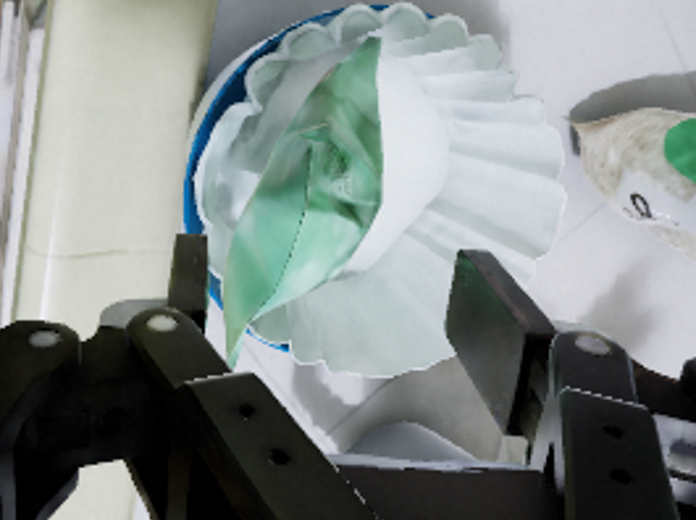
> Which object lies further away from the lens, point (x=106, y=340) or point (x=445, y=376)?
Point (x=445, y=376).
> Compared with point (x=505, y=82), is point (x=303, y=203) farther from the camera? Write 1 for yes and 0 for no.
0
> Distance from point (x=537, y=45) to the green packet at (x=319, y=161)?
171 millimeters.
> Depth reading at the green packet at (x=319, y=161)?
179 millimeters.
